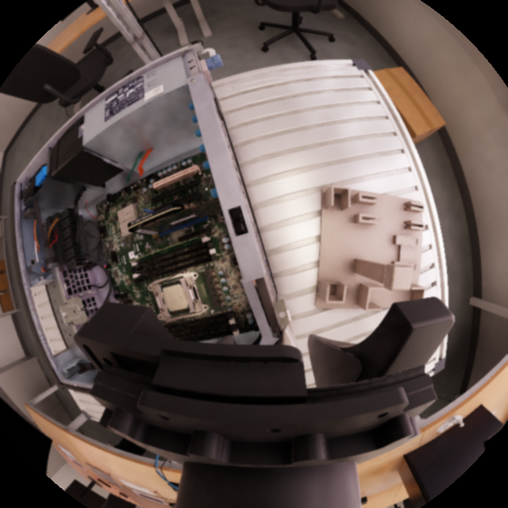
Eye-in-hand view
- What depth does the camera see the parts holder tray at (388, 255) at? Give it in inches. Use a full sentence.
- In camera coordinates, the parts holder tray has a depth of 12.7 inches.
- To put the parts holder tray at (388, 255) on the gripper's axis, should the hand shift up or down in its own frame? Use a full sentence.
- For pointing at the parts holder tray at (388, 255), the required vertical shift in the end effector's frame is down.
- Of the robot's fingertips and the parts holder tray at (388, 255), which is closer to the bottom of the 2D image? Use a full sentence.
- The robot's fingertips are nearer the bottom of the 2D image than the parts holder tray at (388, 255).
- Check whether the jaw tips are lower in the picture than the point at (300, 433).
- No.
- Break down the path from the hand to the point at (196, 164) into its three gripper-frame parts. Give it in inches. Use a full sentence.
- Your fingertips get to the point at (196, 164) if you move the hand 4.9 inches to the left, 4.6 inches up and 9.6 inches forward.
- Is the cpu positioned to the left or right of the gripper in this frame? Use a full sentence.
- Compared with the jaws, the cpu is off to the left.
